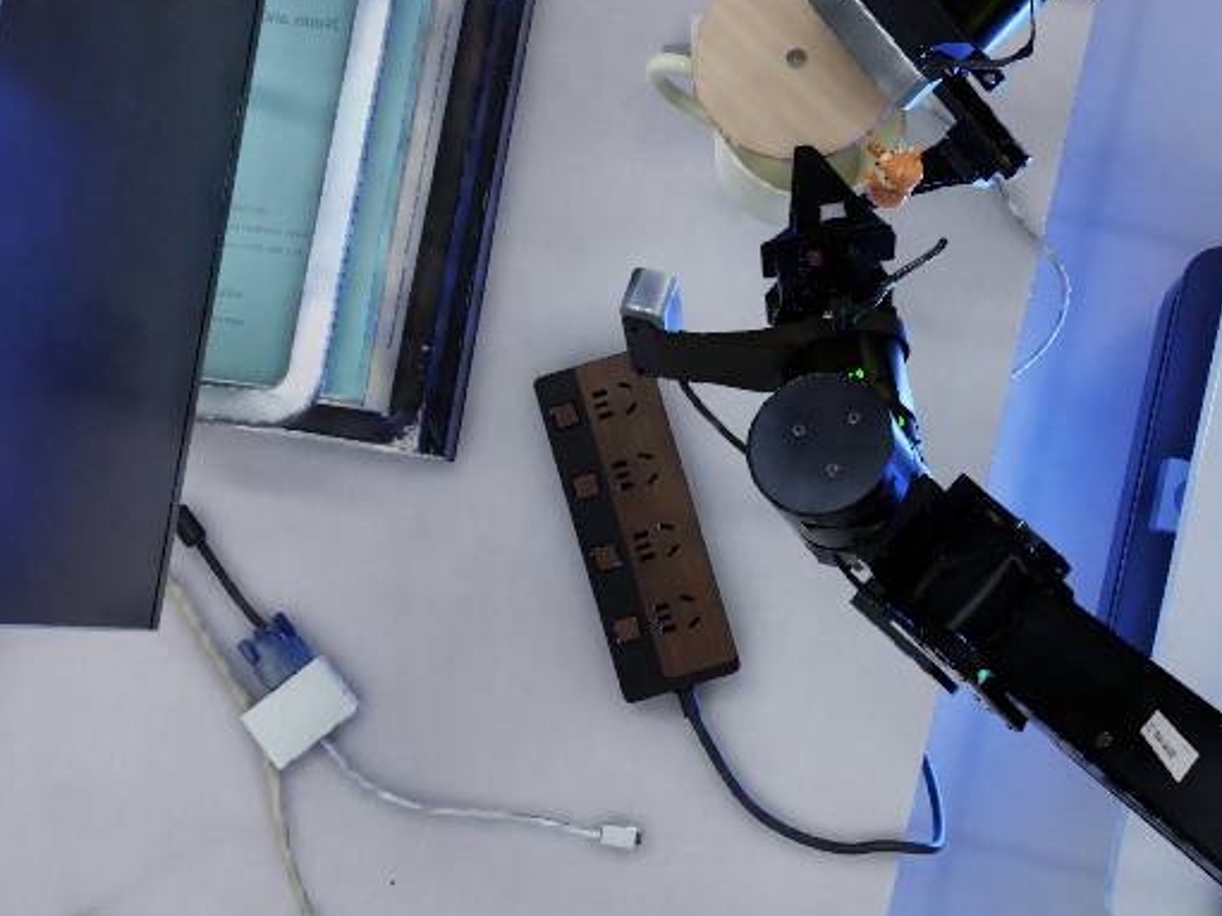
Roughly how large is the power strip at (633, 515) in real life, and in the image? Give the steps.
True span ≈ 20.8 cm
Endpoints: (588, 361), (692, 716)
Apparent span = √((692 - 588)² + (716 - 361)²) = 370 px
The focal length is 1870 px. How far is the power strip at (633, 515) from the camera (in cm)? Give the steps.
Depth = focal length · true span / apparent span = 1870 · 20.8 / 370 = 105.1 cm
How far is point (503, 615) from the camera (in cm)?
107.6
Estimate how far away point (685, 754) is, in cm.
106.6
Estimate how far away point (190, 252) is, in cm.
87.3
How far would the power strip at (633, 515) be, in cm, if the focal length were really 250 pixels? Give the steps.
Depth = focal length · true span / apparent span = 250 · 20.8 / 370 = 14.1 cm
